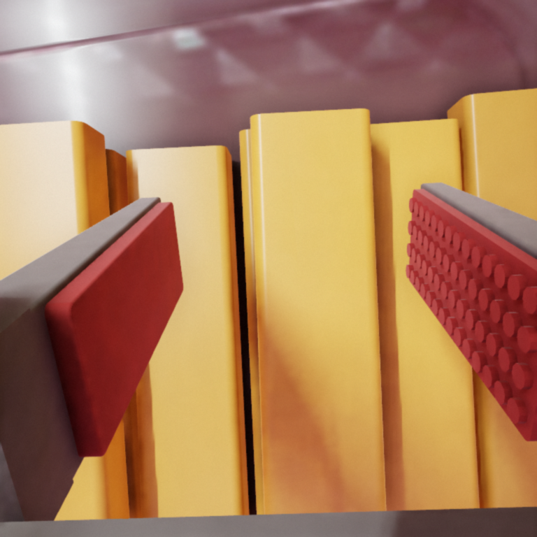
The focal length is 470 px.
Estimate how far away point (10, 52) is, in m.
0.17
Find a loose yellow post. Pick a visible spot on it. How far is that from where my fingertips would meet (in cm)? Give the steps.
Where the fingertips would meet: at (291, 239), depth: about 10.8 cm
Loose yellow post: at (331, 357), depth: about 12.2 cm
Forward = object depth - fingertip depth = 12.2 - 10.8 = 1.4 cm
Right of the fingertips: about 1.1 cm
Down from the fingertips: about 3.0 cm
Distance = sqrt(forward^2 + right^2 + down^2) = sqrt(1.4^2 + 1.1^2 + 3.0^2) = 3.5 cm
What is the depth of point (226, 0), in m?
0.16
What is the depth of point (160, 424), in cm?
14.5
